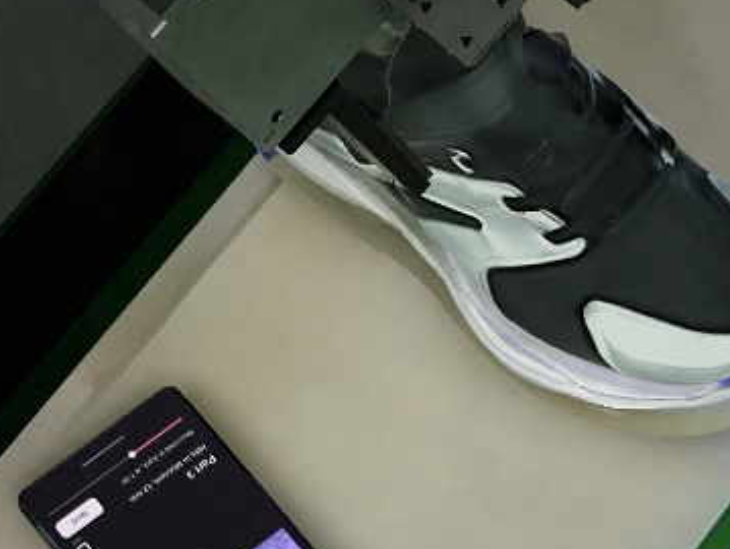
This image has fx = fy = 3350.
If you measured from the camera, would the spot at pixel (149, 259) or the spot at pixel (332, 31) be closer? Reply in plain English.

The spot at pixel (332, 31).

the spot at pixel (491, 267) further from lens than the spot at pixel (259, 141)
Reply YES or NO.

YES

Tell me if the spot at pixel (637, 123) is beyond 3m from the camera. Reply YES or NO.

NO

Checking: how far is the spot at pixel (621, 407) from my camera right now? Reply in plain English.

The spot at pixel (621, 407) sits about 1.23m away.

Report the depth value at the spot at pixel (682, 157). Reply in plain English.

1.21m.

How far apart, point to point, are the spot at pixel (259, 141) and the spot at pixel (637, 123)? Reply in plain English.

roughly 0.24m

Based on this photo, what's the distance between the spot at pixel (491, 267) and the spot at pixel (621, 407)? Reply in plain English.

Around 0.07m, point to point.

